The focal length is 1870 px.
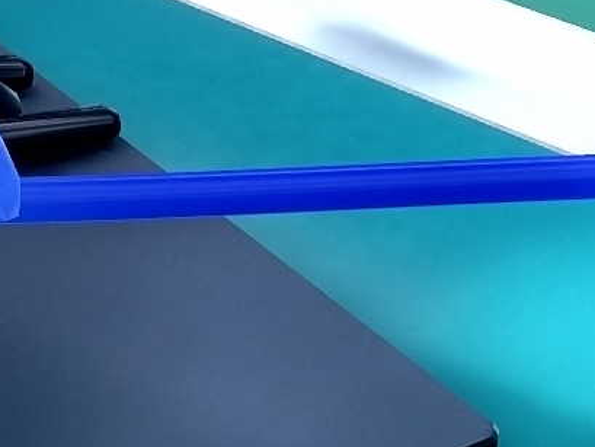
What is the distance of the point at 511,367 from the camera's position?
26.3 cm

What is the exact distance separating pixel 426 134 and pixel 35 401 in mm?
107

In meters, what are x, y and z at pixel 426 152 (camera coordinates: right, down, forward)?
(0.022, -0.012, 0.318)

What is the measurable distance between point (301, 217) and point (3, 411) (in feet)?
0.243

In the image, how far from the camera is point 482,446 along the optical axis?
0.779 ft

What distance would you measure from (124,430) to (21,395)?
0.050 ft

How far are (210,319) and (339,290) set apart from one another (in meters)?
0.027

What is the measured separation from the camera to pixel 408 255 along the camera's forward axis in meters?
0.288

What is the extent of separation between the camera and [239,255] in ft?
0.896

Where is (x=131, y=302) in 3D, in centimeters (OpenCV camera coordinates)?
(-2.3, 1.1, 26.1)

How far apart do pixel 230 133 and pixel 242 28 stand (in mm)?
43

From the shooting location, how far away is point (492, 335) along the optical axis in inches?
10.63

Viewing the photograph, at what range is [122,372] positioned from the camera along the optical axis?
0.246 meters

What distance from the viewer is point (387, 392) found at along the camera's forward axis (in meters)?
0.246

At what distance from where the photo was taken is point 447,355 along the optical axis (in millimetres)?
265

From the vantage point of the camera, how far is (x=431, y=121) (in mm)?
327

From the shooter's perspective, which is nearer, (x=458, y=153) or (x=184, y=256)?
(x=184, y=256)

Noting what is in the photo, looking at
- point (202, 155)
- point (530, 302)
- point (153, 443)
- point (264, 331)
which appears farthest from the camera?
point (202, 155)

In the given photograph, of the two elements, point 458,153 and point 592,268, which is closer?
point 592,268

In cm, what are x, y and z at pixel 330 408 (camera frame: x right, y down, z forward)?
(0.4, 2.4, 24.2)

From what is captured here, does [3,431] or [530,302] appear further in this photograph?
[530,302]

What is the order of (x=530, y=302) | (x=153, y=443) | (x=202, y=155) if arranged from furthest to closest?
(x=202, y=155) → (x=530, y=302) → (x=153, y=443)
